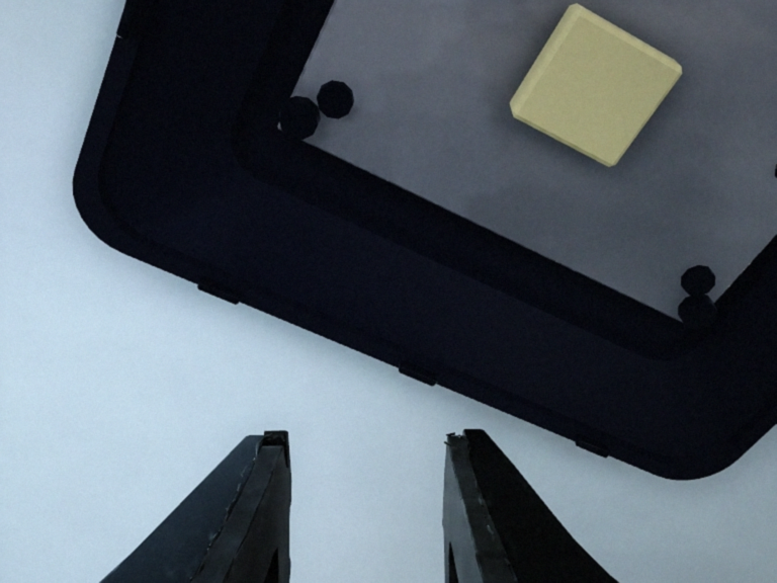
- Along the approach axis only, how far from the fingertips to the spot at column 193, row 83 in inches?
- 0.9 in
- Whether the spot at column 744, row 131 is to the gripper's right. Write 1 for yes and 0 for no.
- 1
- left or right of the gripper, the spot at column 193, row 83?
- left
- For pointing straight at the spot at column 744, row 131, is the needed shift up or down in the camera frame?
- up
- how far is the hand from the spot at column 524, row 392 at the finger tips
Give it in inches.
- 1.2 in
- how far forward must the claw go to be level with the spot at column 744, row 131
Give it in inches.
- 0.8 in
